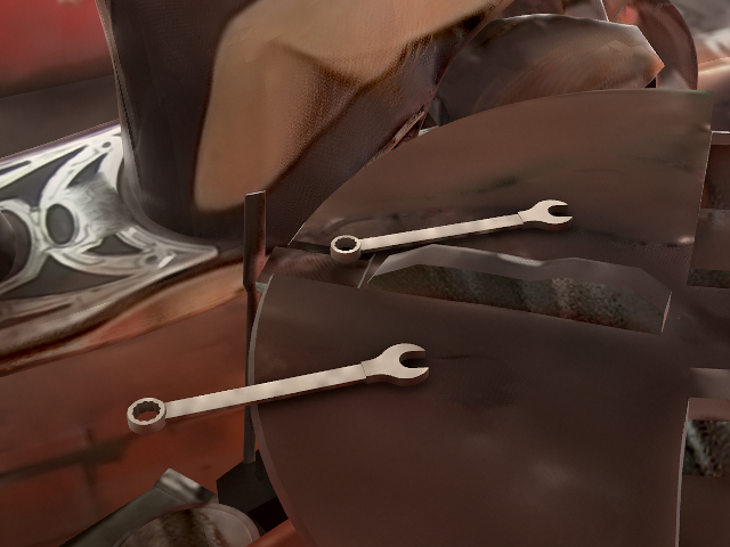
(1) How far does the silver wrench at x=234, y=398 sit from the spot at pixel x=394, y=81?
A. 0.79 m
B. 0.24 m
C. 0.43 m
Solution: A. 0.79 m
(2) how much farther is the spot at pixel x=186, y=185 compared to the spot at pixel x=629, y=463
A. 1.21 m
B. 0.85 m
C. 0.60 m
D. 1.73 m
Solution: B. 0.85 m
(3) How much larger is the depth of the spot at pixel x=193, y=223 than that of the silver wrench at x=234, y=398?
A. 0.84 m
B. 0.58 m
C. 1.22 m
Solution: A. 0.84 m
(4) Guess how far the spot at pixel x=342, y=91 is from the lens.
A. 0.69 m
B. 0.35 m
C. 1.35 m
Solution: C. 1.35 m
